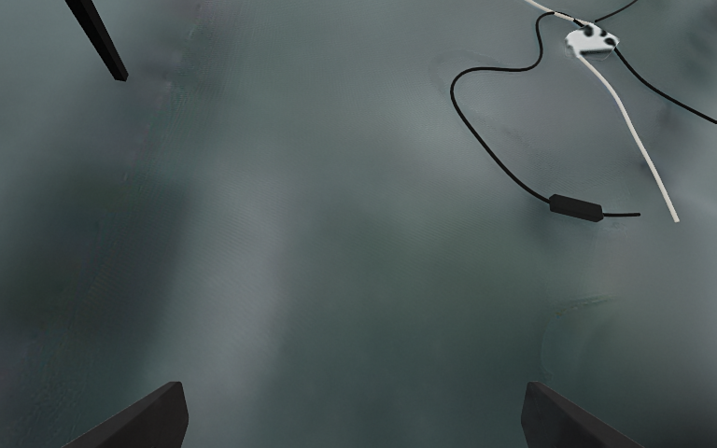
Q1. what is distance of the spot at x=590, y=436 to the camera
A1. Somewhere near 7.1cm.

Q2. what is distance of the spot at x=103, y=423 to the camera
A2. Somewhere near 7.5cm.

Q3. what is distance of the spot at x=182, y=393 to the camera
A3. Somewhere near 9.7cm.

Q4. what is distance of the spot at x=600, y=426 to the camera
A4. Somewhere near 7.4cm.

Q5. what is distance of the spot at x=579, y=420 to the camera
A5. Somewhere near 7.6cm.

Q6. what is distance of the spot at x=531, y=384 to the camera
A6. Somewhere near 9.4cm.

